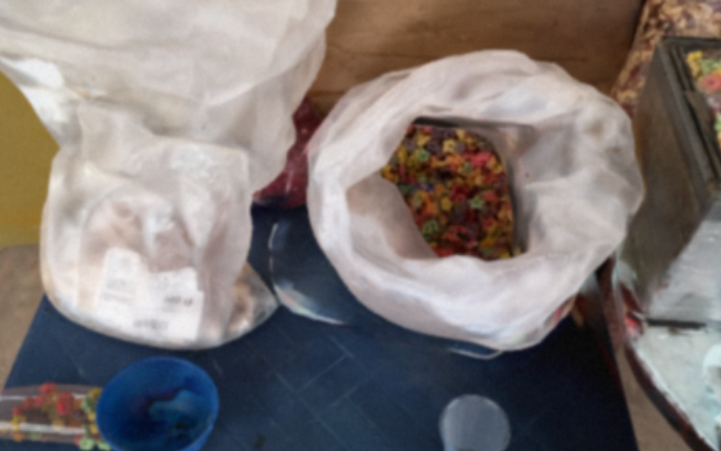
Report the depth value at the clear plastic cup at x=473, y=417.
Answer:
80.3 centimetres
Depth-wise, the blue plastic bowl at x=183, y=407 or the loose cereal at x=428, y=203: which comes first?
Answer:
The blue plastic bowl
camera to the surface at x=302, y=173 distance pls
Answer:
102.5 centimetres
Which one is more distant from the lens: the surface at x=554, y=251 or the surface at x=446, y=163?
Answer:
The surface at x=446, y=163
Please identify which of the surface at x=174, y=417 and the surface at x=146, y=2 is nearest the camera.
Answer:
The surface at x=146, y=2
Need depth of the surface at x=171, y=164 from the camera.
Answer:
76.2 centimetres
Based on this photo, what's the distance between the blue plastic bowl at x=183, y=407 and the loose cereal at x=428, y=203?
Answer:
41.1 centimetres
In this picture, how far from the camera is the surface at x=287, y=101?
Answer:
83.5 centimetres
